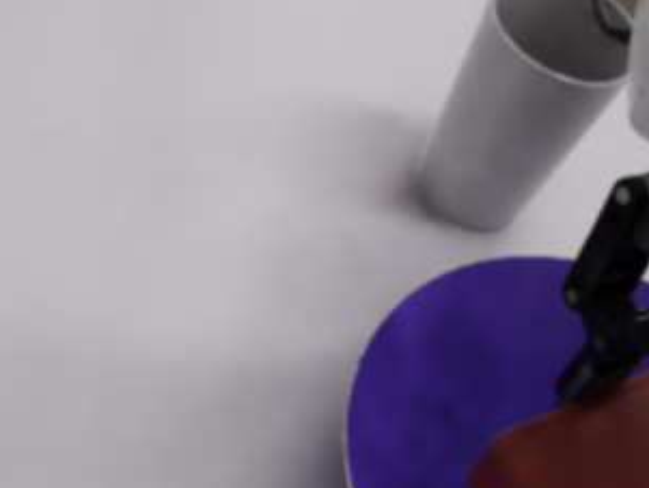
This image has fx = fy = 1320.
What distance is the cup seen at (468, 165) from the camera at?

569 mm

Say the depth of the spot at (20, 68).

575 mm

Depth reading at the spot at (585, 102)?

530 mm

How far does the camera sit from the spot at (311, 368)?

524 mm

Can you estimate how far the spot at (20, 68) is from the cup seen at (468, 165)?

198 mm

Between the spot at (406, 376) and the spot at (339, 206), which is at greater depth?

the spot at (339, 206)

